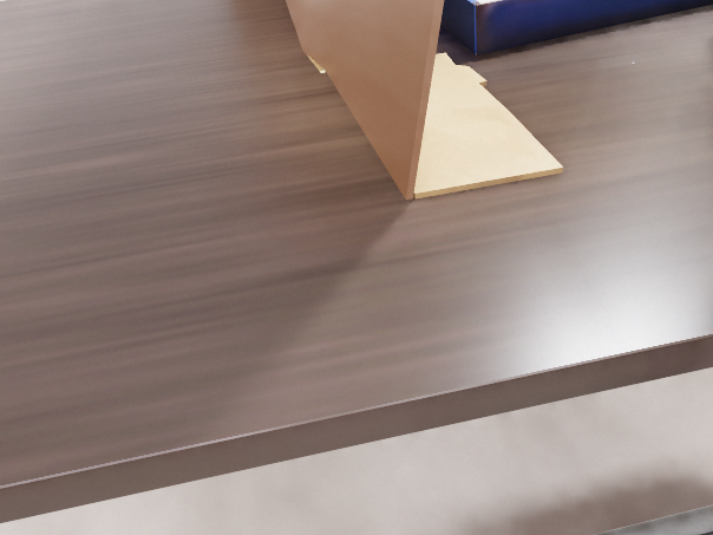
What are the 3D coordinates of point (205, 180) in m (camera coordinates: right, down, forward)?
(-0.090, -0.053, 0.328)

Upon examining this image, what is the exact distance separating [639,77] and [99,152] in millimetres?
376

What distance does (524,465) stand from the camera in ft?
3.074

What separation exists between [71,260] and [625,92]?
35.4 cm

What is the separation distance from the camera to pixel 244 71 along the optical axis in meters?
0.440

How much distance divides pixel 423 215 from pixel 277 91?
19.0 cm

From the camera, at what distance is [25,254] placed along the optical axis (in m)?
0.295

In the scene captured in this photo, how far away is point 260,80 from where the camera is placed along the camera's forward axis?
0.423 meters

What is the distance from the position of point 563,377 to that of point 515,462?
817mm

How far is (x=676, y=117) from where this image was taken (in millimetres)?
321

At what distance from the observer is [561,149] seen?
0.310 meters

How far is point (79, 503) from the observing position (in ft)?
0.703

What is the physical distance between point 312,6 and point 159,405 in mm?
331

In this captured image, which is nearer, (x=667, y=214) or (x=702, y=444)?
(x=667, y=214)

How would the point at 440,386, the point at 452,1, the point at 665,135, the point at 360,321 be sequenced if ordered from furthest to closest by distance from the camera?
the point at 452,1 → the point at 665,135 → the point at 360,321 → the point at 440,386

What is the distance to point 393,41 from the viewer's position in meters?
0.277

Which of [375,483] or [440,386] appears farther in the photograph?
[375,483]

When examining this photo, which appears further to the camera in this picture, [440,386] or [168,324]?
[168,324]

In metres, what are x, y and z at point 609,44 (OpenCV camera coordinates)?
(0.201, -0.177, 0.407)

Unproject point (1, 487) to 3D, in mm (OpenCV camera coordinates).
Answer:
(-124, 76, 200)

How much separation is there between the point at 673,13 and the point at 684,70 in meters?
0.115

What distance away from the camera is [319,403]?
0.679 ft

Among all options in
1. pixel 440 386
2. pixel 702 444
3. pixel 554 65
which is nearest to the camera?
pixel 440 386
